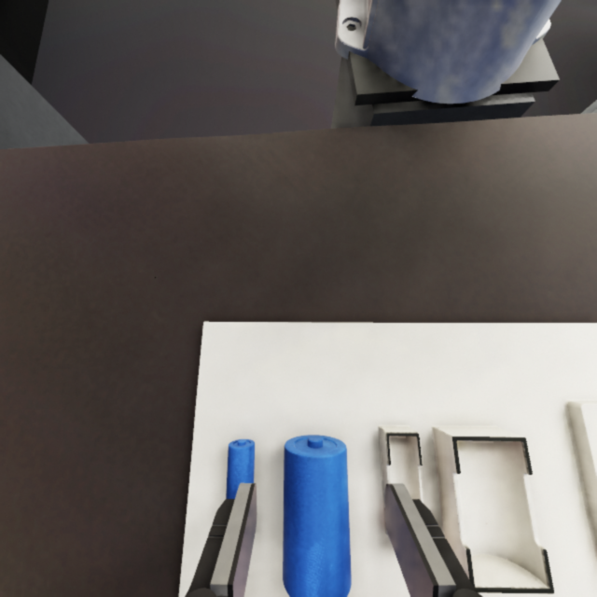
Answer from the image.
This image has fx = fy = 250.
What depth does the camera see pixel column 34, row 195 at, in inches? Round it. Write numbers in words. seven inches
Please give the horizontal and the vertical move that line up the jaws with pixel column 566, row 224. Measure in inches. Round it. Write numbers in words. seven inches right, five inches up
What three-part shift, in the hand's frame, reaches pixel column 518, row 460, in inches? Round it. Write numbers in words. four inches right, zero inches up, one inch forward
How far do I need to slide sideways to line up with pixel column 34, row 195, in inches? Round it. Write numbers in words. eight inches left
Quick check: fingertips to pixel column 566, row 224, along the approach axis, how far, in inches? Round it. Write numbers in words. four inches
